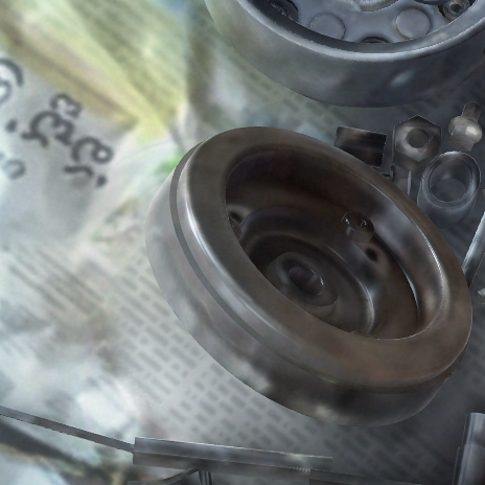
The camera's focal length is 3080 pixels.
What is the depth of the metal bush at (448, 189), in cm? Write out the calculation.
Physical size: about 2.0 cm
Endpoints: (420, 182), (476, 196)
Size in the image = sqrt((476 - 420)^2 + (196 - 182)^2) = 58 px
Distance from the camera = focal length * physical size / size in the image = 3080 * 2.0 / 58 = 106.2 cm
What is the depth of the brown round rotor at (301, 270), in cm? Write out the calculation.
Physical size: about 11.1 cm
Endpoints: (171, 171), (446, 380)
Size in the image = sqrt((446 - 171)^2 + (380 - 171)^2) = 345 px
Distance from the camera = focal length * physical size / size in the image = 3080 * 11.1 / 345 = 99.1 cm
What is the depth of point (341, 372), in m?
0.960
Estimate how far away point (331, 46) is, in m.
1.030
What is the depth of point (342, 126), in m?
1.066
